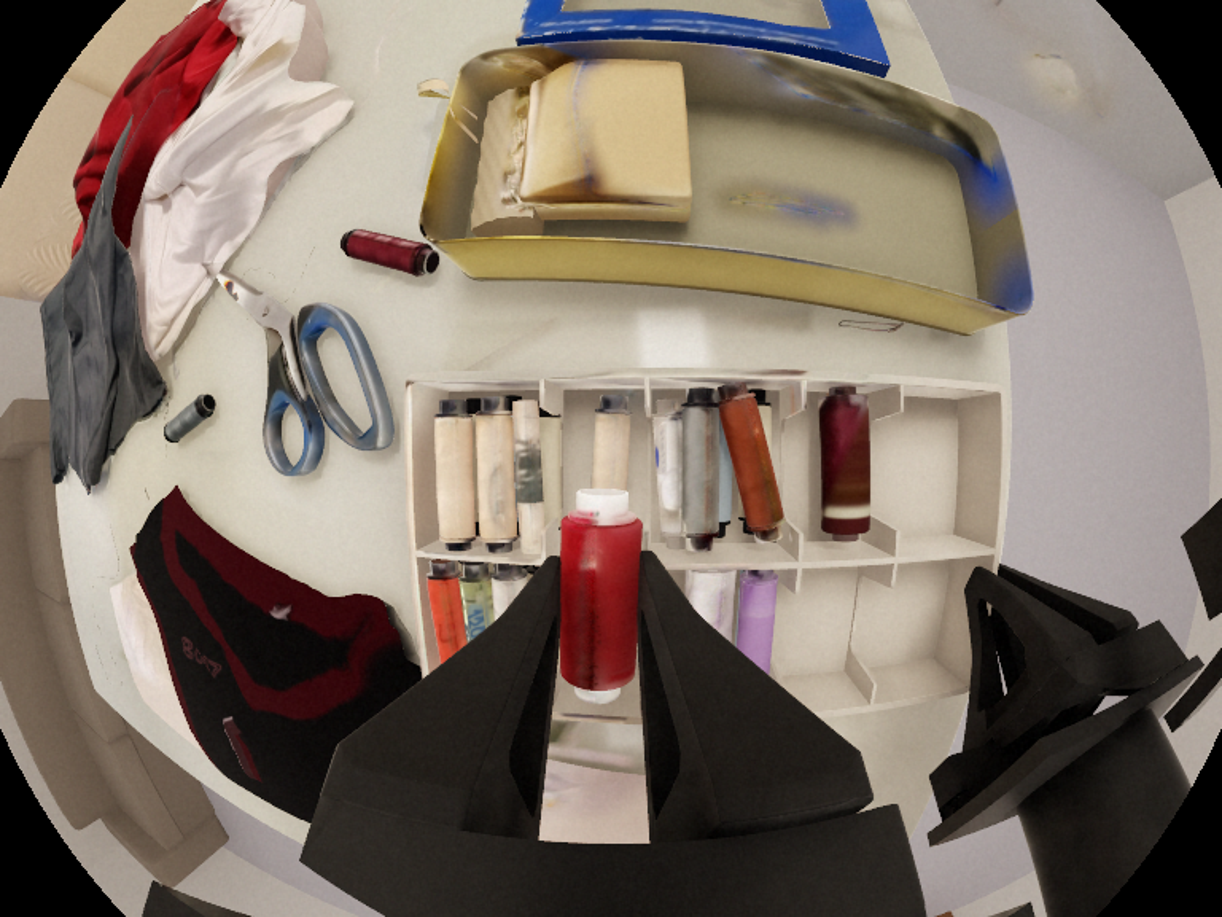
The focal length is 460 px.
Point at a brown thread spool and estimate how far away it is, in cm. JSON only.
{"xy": [747, 414], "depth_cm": 15.9}
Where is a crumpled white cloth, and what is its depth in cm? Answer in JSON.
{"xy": [206, 163], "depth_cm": 15.7}
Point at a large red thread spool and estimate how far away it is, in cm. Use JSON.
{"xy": [600, 615], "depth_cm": 10.8}
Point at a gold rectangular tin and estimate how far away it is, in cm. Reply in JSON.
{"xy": [826, 166], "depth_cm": 17.7}
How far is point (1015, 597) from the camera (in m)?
0.117
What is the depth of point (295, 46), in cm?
16.1
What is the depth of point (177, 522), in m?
0.219
